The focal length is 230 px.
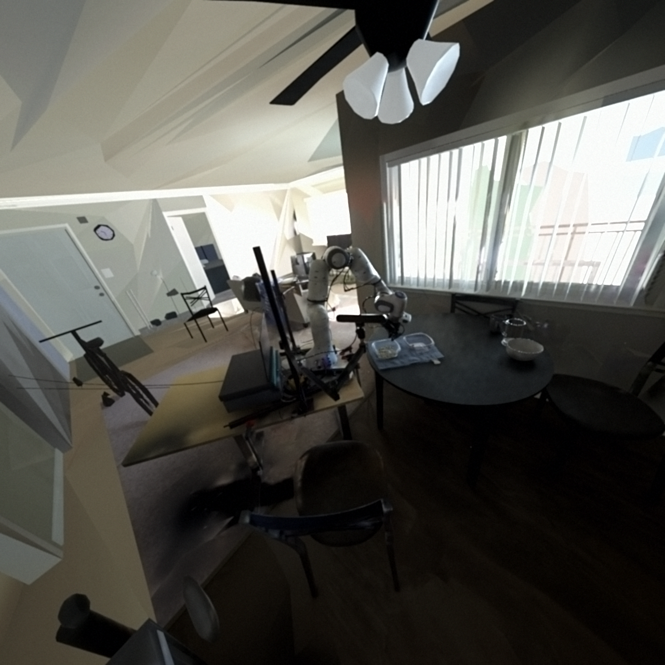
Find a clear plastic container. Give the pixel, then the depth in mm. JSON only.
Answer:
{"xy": [419, 347], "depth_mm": 1449}

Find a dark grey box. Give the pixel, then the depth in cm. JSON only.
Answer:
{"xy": [258, 370], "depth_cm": 133.3}

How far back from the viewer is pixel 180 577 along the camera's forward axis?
1269 millimetres

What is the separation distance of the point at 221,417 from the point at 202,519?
868mm

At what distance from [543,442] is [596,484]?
29.7 cm

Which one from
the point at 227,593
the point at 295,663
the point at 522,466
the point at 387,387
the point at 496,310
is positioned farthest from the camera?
the point at 387,387

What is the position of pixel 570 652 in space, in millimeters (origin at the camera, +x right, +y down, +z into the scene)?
(937, 1260, 893)

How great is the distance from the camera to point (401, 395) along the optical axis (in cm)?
218.6

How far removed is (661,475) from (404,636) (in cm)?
151.5

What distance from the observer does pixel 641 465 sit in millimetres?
1396

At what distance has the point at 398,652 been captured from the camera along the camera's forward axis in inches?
37.54

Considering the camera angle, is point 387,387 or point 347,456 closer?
point 347,456

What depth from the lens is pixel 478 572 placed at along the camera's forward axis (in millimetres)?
1114

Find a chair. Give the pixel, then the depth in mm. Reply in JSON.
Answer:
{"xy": [360, 501], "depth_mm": 1045}

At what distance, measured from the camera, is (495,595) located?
104.5 centimetres

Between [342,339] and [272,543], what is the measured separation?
91.15 inches

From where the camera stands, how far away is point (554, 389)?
142.7cm

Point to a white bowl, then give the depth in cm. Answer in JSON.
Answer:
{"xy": [524, 347], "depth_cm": 134.6}

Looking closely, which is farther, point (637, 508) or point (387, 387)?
point (387, 387)

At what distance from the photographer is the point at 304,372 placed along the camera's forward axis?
0.783 meters

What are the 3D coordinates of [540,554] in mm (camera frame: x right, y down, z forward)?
(1042, 1110, 1137)
